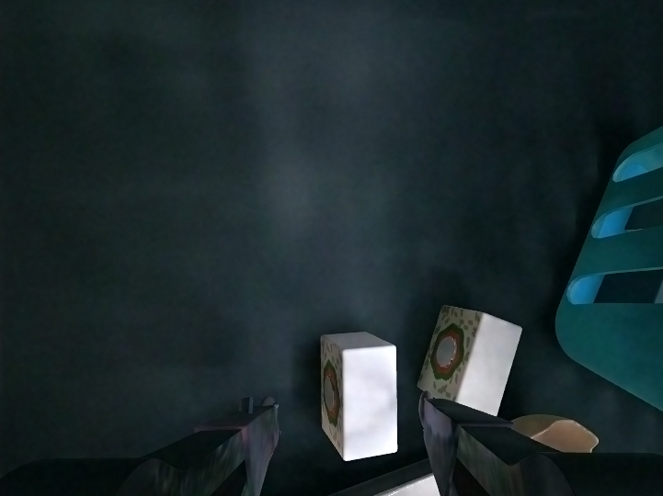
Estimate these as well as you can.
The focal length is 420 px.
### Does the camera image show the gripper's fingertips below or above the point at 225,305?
Below

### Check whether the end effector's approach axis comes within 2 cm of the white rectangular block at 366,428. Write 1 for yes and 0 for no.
1

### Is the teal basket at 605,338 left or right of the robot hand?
Right

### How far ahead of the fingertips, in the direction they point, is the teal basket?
Approx. 2.9 cm

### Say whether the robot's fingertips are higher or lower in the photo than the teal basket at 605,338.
Lower

